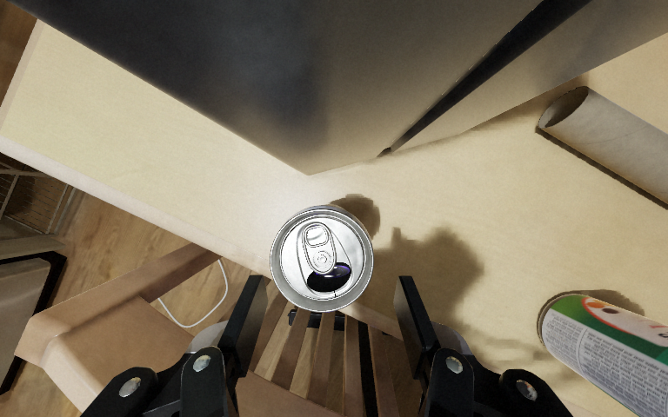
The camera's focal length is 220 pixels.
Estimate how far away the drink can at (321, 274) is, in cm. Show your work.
True size ≈ 5.6 cm
Endpoints: (321, 205), (321, 312)
Size in pixels = 312 − 205 = 107 px
Depth = focal length × true size ÷ size in pixels = 220 × 5.6 ÷ 107 = 11.5 cm
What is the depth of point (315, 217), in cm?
11.5
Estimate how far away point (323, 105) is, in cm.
7.5
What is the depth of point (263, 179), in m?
0.26
